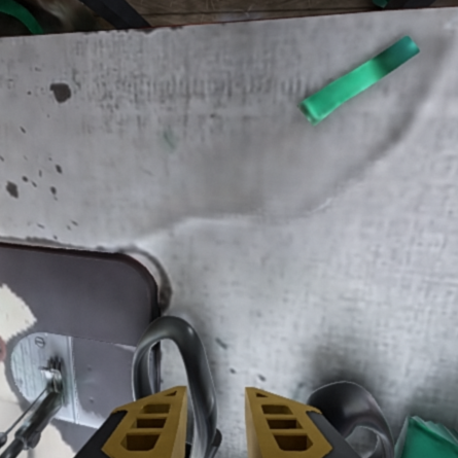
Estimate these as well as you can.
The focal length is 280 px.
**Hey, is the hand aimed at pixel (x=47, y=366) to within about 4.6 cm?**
no

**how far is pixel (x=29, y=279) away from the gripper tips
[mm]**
Roughly 125 mm.

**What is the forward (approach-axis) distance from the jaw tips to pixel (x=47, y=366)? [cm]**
Pixel (x=47, y=366): 4.3 cm.

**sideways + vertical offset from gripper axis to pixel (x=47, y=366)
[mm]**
Move 104 mm to the left and 13 mm down.

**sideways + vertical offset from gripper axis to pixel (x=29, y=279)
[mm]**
To line the gripper up with pixel (x=29, y=279) in its own frame, it should move 110 mm to the left and 44 mm up.

